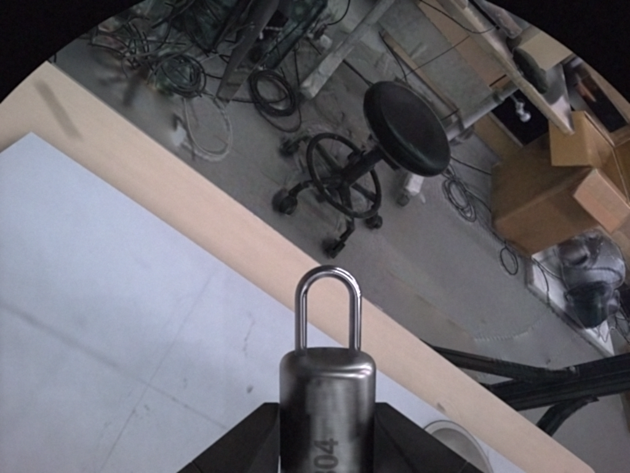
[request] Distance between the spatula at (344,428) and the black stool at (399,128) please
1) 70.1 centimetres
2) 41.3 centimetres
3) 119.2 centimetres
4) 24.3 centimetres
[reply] 3
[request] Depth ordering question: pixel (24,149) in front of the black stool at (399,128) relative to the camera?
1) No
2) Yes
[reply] 2
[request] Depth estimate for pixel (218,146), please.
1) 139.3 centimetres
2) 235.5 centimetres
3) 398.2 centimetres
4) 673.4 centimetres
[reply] 1
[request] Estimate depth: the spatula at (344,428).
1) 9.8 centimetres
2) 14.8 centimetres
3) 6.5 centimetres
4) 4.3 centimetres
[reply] 1
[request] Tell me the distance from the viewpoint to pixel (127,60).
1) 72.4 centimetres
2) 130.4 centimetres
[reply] 2
